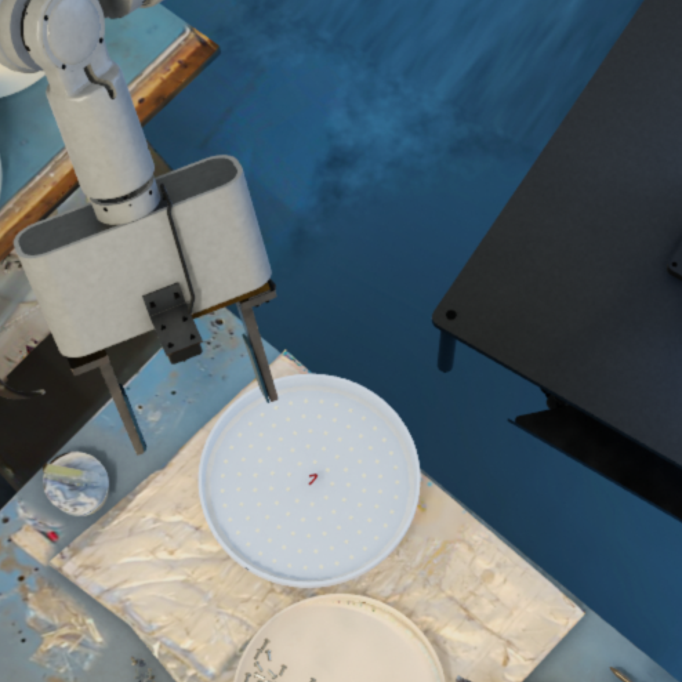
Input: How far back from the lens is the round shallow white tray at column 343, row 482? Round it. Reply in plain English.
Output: The camera is 1.4 m from the round shallow white tray at column 343, row 482.
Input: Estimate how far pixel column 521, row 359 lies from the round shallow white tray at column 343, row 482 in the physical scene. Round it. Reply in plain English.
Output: That's roughly 0.6 m.
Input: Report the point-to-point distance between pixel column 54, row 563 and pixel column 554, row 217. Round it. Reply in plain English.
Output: 0.9 m or so.
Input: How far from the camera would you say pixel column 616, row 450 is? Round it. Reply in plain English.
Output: 2.2 m, roughly.
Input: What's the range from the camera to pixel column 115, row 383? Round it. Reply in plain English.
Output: 1.3 m or so.
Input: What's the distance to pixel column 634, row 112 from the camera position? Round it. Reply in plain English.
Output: About 2.2 m from the camera.
